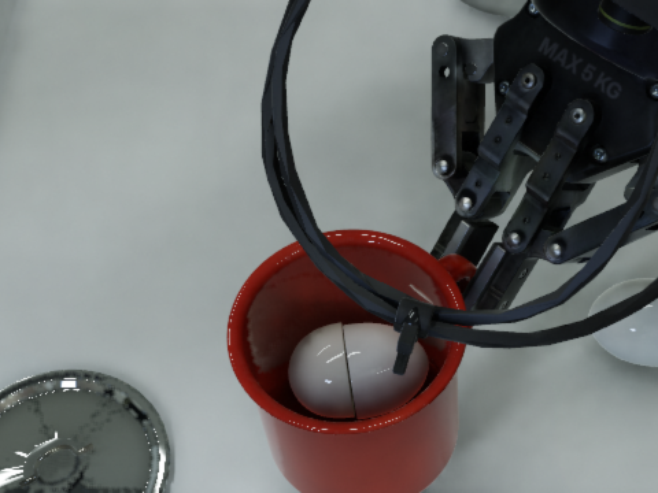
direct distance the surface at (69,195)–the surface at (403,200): 0.17 m
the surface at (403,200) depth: 0.77 m
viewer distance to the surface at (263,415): 0.60 m
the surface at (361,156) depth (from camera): 0.79 m
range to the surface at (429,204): 0.77 m
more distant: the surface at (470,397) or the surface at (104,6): The surface at (104,6)
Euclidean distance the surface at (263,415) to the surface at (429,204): 0.20 m
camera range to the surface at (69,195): 0.78 m
